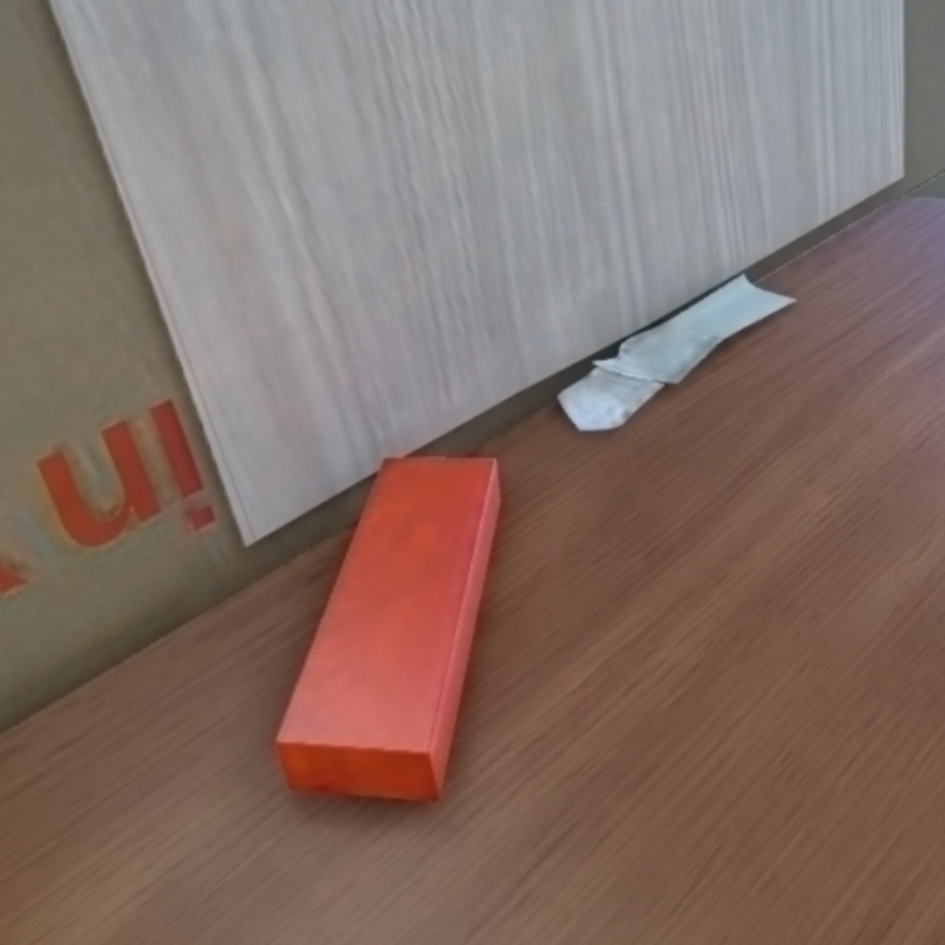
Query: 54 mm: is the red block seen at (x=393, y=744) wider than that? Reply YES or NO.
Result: NO
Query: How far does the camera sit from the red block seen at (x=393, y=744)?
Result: Estimated at 163 mm.
